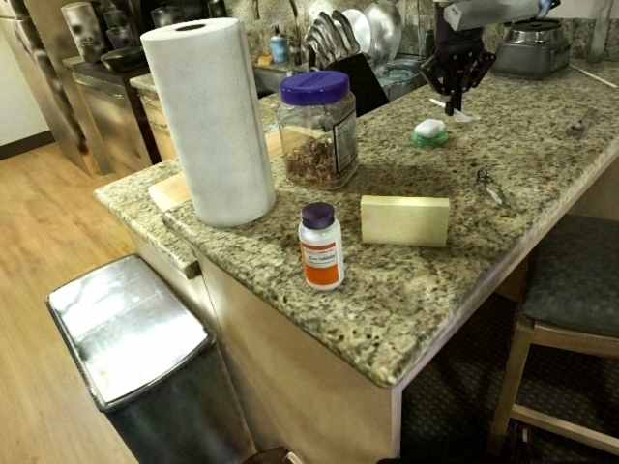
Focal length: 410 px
[request] Can you tell whether the white paper towel roll is broader than 70 millimetres? (Y/N)
[reply] Y
[request] Can you tell whether the closed jar at (313, 141) is broader than 200 millimetres? (Y/N)
[reply] N
[request] What's the span of the pale yellow sponge along its longest direction (millimeters)?
[reply] 113 millimetres
[request] How far back from the lens is the closed jar at (313, 141) (millimeters)?
[reply] 674 millimetres
[request] Please estimate the real-world length of the white paper towel roll, taking its longest visible dimension. (in millimeters)
[reply] 300 millimetres
[request] Camera distance of the pedal bin (millimeters)?
[reply] 847 millimetres
[request] Does the pale yellow sponge or the wooden chair sit farther from the camera?
[reply] the wooden chair
